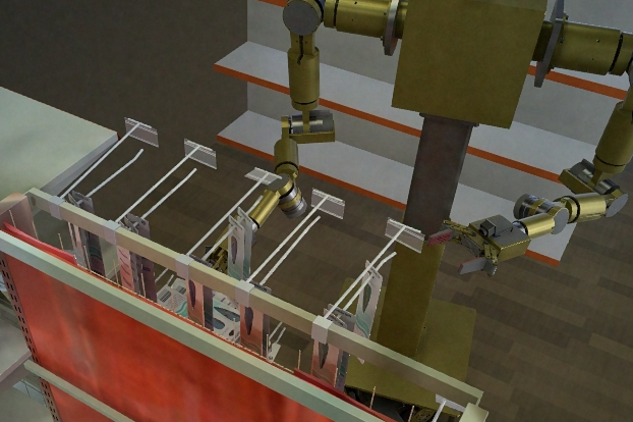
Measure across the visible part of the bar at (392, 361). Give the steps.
Real size ≈ 24.4 cm
Opposite edges: (327, 332), (479, 401)
Size in the image = √((479 − 327)² + (401 − 332)²) = 167 px
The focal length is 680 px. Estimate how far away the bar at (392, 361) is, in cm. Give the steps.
Depth = focal length × real size / size in the image = 680 × 24.4 / 167 = 99.4 cm
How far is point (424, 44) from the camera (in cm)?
158.2
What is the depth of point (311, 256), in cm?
310.6
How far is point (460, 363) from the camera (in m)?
2.322
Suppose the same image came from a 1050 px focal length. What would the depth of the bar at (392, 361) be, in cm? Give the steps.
Depth = focal length × real size / size in the image = 1050 × 24.4 / 167 = 153.4 cm
